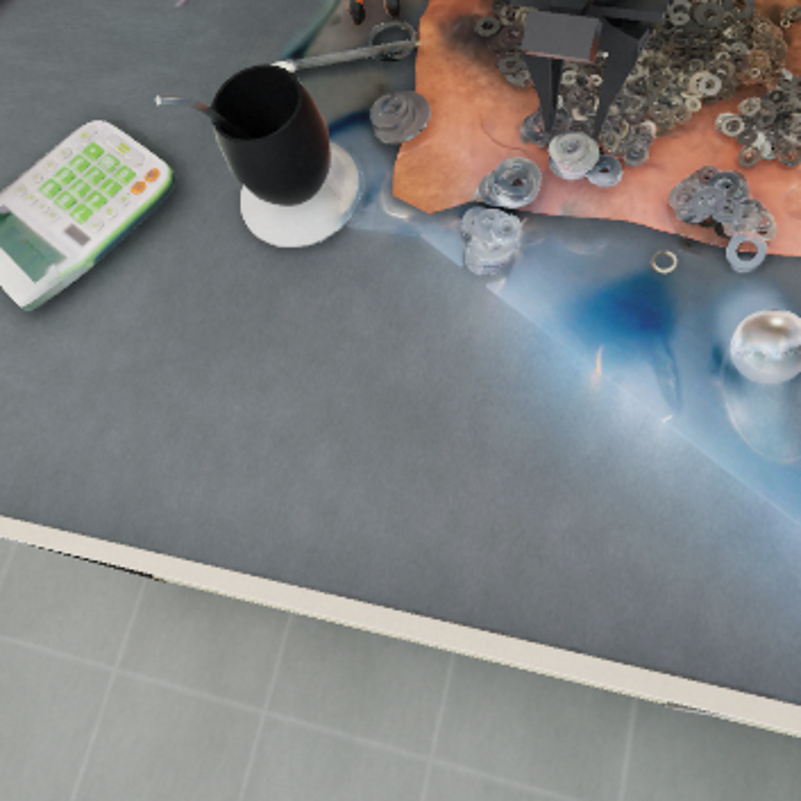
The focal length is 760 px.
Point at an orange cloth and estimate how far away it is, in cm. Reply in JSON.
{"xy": [445, 166], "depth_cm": 64.7}
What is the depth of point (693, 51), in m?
0.62
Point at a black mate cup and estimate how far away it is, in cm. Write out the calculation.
Pixel: (302, 166)
Endpoints: (231, 172), (328, 139)
Span in the image = sqrt((328 - 231)**2 + (172 - 139)**2) = 102 px
Real span ~ 8.0 cm
Distance = focal length * real span / span in the image = 760 * 8.0 / 102 = 59.6 cm
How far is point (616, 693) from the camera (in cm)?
146.3
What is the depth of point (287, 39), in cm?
72.9
